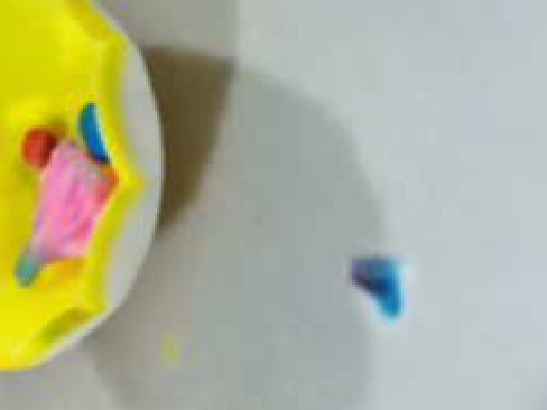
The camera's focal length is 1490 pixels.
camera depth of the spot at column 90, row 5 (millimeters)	196
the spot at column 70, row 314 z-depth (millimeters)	198
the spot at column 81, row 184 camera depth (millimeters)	216
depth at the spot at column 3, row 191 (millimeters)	232
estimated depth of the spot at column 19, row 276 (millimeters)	222
